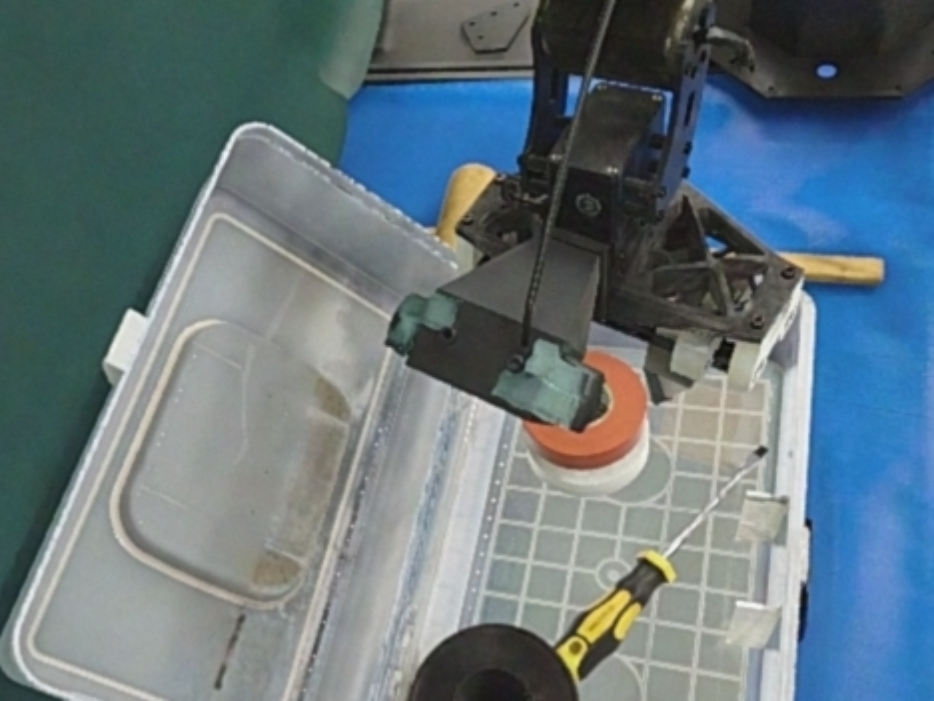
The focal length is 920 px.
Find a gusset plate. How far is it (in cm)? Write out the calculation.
Pixel: (493, 32)
Endpoints: (469, 42), (530, 16)
Apparent size = √((530 - 469)² + (42 - 16)²) = 66 px
Real size ≈ 5.8 cm
Distance = focal length × real size / apparent size = 920 × 5.8 / 66 = 80.8 cm
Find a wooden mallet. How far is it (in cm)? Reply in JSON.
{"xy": [863, 270], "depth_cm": 58.5}
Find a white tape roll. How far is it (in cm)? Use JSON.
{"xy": [617, 474], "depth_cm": 54.2}
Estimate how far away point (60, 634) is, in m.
0.454
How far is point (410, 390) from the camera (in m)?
0.589
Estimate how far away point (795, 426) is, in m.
0.471
